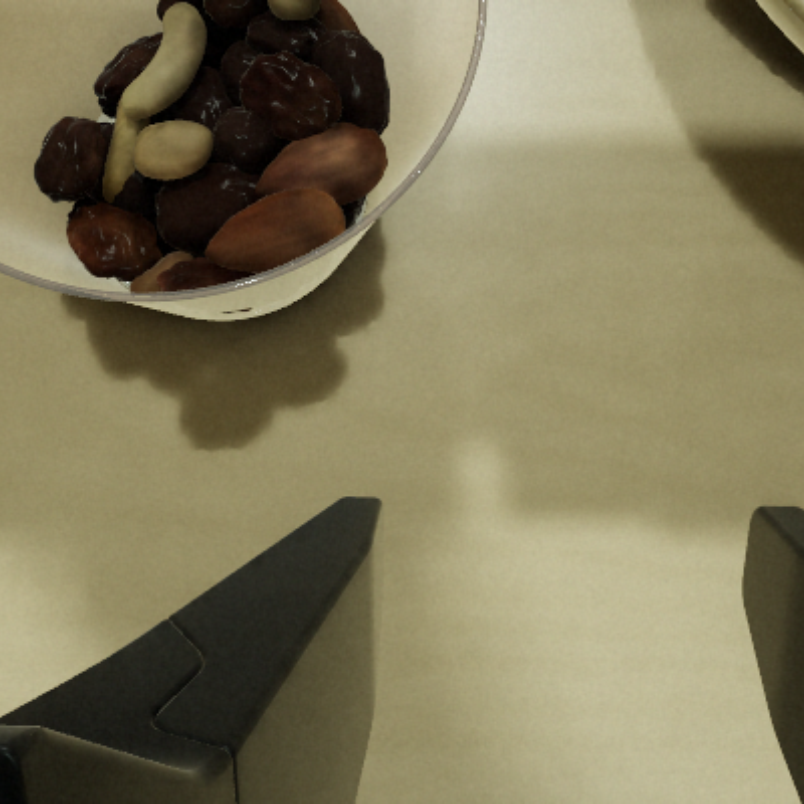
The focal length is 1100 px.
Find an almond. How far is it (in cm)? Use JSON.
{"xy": [324, 167], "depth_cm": 18.4}
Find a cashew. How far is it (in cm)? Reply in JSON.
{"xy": [187, 51], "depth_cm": 18.9}
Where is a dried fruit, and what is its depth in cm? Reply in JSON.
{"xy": [280, 79], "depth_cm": 18.3}
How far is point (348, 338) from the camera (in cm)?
20.9
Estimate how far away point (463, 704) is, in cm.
19.5
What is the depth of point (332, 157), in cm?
18.4
